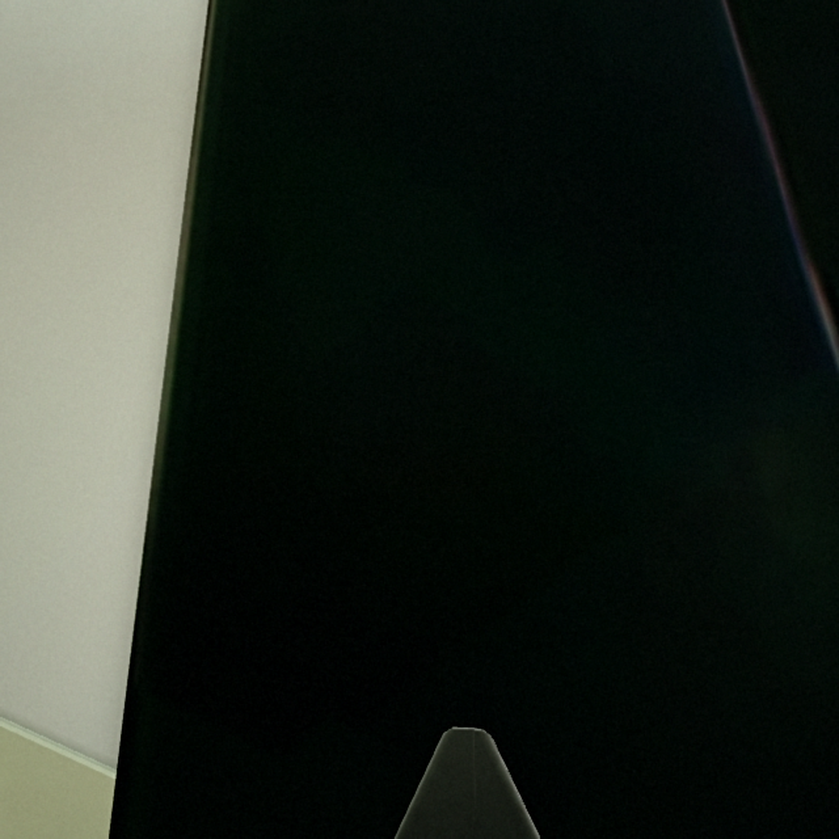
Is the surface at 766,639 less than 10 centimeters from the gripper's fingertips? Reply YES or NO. YES.
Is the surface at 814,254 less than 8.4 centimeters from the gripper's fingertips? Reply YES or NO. NO.
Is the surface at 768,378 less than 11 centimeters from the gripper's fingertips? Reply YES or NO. YES.
